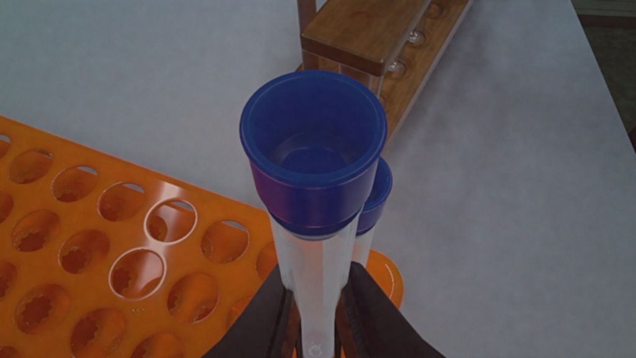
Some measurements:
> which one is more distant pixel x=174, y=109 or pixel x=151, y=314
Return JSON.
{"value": "pixel x=174, y=109"}
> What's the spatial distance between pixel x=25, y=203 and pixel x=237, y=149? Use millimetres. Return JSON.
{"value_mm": 101}
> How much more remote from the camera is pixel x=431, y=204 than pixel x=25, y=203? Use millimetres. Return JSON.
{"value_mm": 51}
